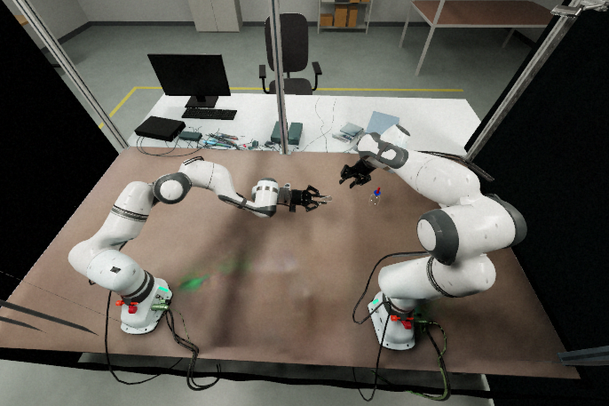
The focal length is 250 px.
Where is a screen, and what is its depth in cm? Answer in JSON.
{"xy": [177, 76], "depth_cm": 193.7}
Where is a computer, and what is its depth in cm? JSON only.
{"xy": [159, 128], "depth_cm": 183.2}
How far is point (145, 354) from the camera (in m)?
0.968
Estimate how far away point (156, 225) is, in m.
1.349
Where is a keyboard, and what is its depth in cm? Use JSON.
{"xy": [194, 113], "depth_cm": 201.3}
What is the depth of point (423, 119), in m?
1.968
